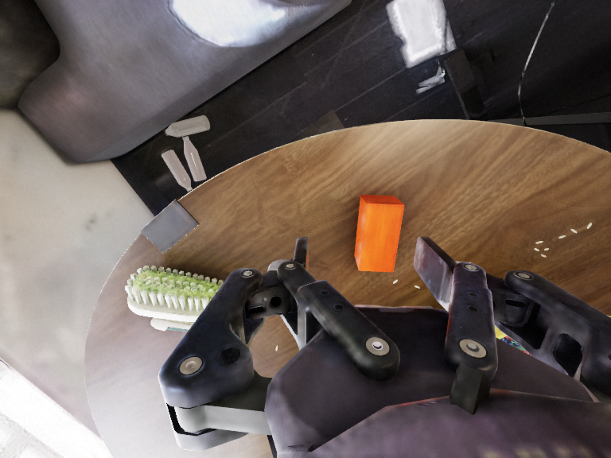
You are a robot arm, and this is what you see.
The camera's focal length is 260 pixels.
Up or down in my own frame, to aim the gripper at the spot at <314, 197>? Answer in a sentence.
It's up in the gripper's frame.
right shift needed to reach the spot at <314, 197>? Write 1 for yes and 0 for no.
0
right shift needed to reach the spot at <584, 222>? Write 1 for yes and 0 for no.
1
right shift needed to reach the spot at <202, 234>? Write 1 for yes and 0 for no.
0
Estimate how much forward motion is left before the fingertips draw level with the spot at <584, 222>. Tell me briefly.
About 6.6 centimeters along the axis.
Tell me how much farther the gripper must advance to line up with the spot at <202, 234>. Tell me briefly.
6.8 centimeters ahead.
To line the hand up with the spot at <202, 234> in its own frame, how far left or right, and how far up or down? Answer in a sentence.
It's 13.4 centimeters left and 2.1 centimeters down.
